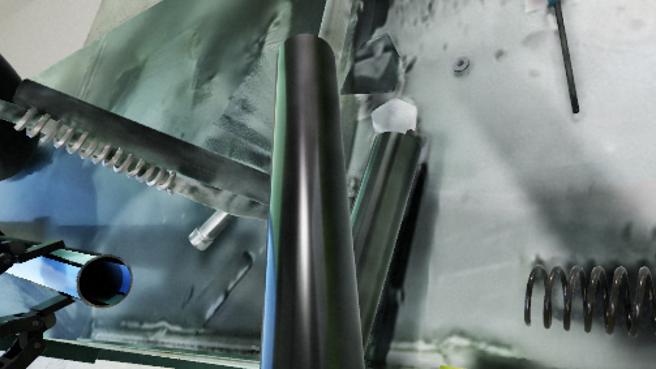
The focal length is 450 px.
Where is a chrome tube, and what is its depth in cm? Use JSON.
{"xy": [114, 277], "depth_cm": 37.3}
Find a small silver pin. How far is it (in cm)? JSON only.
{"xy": [209, 228], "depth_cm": 42.3}
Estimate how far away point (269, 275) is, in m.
0.165
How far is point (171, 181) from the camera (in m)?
0.266
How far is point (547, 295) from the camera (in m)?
0.222
